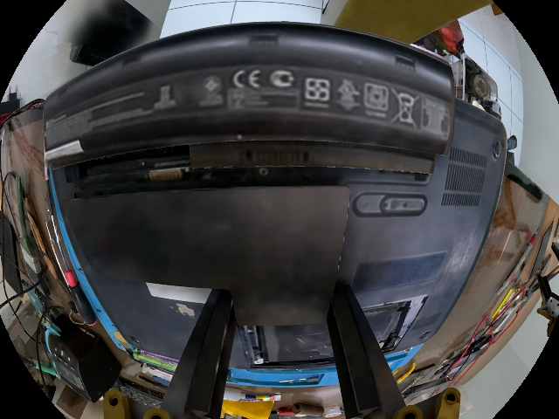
**What is the Euclidean distance between the black laptop battery seen at (300, 117) and the black box seen at (93, 344)? (in mm) Just the number.**
393

**how far apart the black cover panel seen at (272, 276) and pixel (124, 329)
(in mm) Just the number.**
167

**the depth at the black box seen at (93, 344)? (in mm) Just the number.**
174

**Which is more close to camera, the black laptop battery seen at (300, 117) or pixel (124, 329)?**
black laptop battery seen at (300, 117)

**How far does the camera sit from the black cover panel seen at (272, 276)? (in mm) Just the number.**
90

